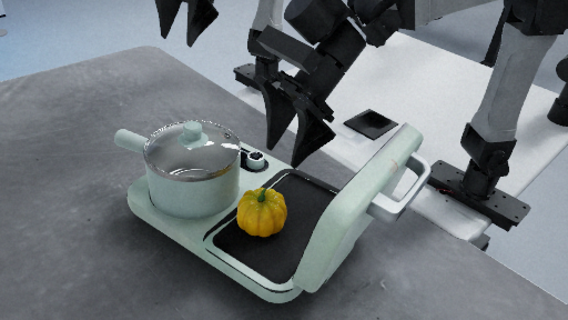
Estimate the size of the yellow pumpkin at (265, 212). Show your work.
True size ≈ 7.9 cm
Opposite edges: (237, 212), (287, 212)
Size in pixels = 287 - 237 = 50 px
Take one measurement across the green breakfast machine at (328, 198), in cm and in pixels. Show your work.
True size ≈ 38.5 cm
Opposite edges: (186, 248), (429, 163)
Size in pixels = √((429 - 186)² + (248 - 163)²) = 257 px
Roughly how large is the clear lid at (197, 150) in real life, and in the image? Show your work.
True size ≈ 15.5 cm
Opposite edges: (144, 150), (240, 150)
Size in pixels = 240 - 144 = 96 px
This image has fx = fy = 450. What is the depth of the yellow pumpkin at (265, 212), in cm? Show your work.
Distance from the camera = focal length × true size / size in pixels = 450 × 7.9 / 50 = 71.1 cm
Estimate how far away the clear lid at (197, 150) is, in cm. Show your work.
Distance from the camera = focal length × true size / size in pixels = 450 × 15.5 / 96 = 72.7 cm
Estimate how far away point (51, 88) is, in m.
1.13
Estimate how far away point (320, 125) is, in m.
0.65
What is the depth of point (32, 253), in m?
0.72
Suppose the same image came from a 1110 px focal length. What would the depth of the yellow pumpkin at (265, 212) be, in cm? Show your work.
Distance from the camera = focal length × true size / size in pixels = 1110 × 7.9 / 50 = 175.4 cm
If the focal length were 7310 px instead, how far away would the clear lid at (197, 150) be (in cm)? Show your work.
Distance from the camera = focal length × true size / size in pixels = 7310 × 15.5 / 96 = 1180.3 cm
